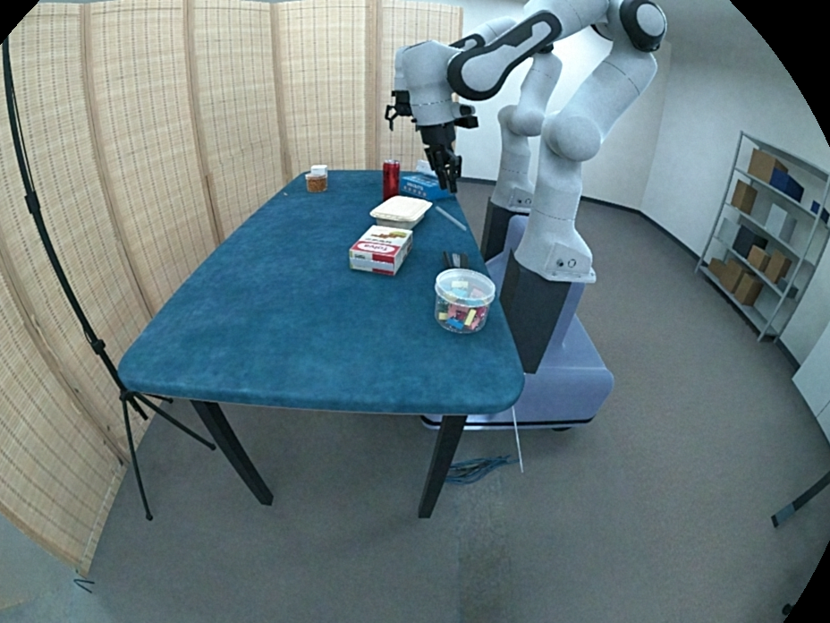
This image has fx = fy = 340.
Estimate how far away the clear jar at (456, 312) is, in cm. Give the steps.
Real size ≈ 8.9 cm
Opposite edges: (435, 309), (486, 317)
Apparent size = √((486 - 435)² + (317 - 309)²) = 52 px
Distance from the camera = focal length × real size / apparent size = 340 × 8.9 / 52 = 58.2 cm
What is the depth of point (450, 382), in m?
0.475
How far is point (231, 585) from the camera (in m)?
0.786
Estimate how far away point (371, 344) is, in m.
0.535
